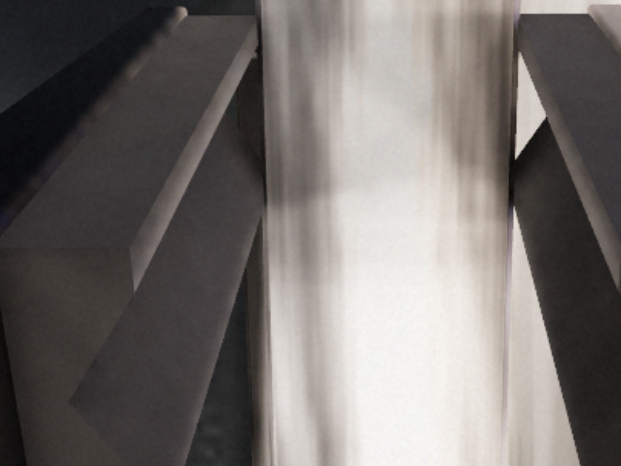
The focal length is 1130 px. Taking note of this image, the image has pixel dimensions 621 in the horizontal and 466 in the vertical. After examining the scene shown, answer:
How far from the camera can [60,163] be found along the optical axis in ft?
0.246

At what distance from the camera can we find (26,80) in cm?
19.7

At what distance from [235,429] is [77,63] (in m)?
0.126

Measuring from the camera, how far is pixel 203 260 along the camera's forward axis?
0.094 m

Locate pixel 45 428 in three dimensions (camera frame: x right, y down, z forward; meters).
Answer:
(-0.015, 0.011, 0.066)

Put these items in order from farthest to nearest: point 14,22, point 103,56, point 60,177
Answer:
point 14,22 > point 103,56 > point 60,177

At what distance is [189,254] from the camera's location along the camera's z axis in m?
0.092

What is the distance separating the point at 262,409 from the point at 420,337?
0.062 meters

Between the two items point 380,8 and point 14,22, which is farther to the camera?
point 14,22

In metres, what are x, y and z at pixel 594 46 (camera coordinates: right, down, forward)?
(0.026, -0.017, 0.101)

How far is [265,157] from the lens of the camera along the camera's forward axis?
0.391 ft

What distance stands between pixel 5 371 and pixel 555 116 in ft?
0.147

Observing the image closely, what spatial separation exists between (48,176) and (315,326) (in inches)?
2.18

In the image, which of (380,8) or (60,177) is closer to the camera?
(60,177)

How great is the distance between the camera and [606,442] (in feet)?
0.226

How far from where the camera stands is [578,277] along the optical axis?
8.7 cm

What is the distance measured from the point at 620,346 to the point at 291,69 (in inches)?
2.12

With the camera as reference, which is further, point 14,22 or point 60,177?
point 14,22

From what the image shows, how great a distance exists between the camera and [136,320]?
7.8 cm

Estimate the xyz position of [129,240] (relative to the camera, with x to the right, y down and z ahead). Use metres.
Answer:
(-0.010, 0.000, 0.062)

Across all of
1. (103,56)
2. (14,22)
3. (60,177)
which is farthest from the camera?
(14,22)

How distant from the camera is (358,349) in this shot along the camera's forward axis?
0.123 metres

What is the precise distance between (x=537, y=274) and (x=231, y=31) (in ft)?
0.125
